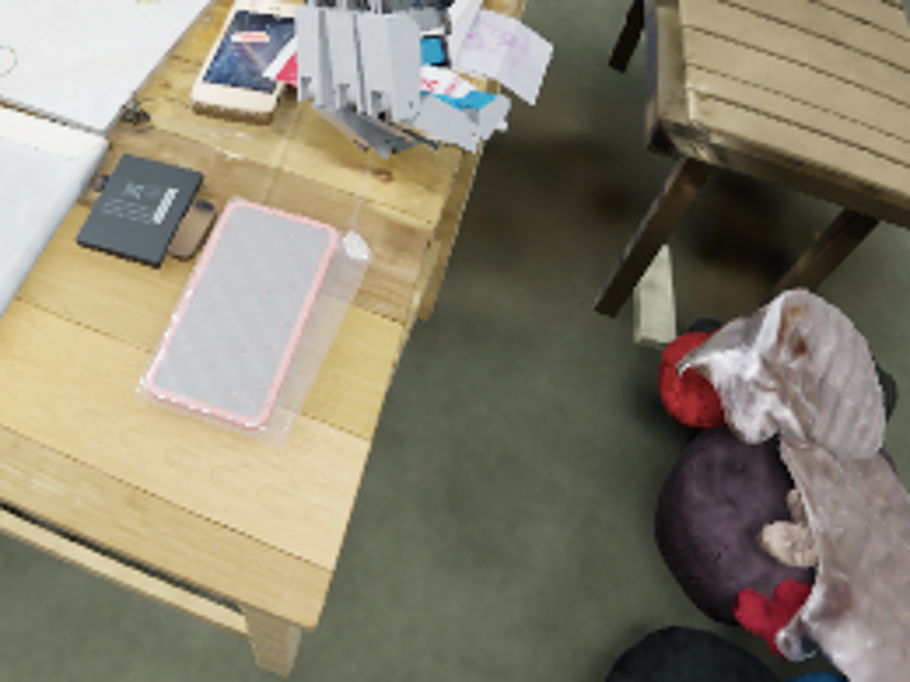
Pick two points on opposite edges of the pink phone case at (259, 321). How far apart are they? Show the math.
Real size ~ 10.3 cm
Endpoints: (185, 288), (325, 352)
Apparent size = sqrt((325 - 185)**2 + (352 - 288)**2) = 154 px
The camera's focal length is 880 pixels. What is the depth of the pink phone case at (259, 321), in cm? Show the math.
Depth = focal length * real size / apparent size = 880 * 10.3 / 154 = 58.9 cm
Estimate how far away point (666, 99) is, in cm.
93.8
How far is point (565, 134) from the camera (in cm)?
161.6
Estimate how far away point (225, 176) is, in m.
0.623
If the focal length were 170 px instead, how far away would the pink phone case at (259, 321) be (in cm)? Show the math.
Depth = focal length * real size / apparent size = 170 * 10.3 / 154 = 11.4 cm
